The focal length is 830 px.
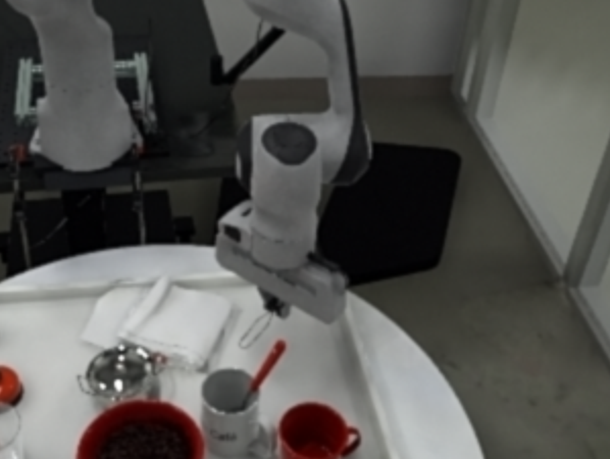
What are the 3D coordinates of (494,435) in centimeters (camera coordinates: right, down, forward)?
(47.4, 51.4, 214.1)

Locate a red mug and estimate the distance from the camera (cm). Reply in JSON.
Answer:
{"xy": [305, 437], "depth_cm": 117.6}

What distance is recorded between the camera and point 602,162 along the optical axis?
2.293m

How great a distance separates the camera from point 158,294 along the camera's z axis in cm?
133.2

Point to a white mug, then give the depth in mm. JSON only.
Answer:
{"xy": [213, 390], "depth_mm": 1165}

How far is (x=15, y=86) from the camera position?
5.179ft

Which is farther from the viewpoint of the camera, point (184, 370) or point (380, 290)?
point (380, 290)

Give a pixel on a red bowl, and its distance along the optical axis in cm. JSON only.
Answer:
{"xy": [103, 429], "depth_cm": 112.3}

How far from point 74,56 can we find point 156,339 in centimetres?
44.6

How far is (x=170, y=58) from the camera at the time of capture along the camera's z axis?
173.5cm

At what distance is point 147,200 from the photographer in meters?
2.305

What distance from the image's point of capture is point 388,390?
4.181ft

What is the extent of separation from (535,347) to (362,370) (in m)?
1.256

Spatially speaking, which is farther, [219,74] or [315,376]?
[219,74]

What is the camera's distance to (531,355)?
2.359 m

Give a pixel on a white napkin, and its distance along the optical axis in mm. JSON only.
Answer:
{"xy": [156, 309], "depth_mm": 1322}

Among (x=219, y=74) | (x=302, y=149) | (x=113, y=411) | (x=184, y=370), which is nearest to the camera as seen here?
(x=302, y=149)

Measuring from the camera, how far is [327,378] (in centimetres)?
127.4

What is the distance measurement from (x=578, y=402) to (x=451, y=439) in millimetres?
1156

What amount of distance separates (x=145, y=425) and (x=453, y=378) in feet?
4.233

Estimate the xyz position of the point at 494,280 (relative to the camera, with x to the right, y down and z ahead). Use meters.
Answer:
(0.579, 0.153, 2.588)
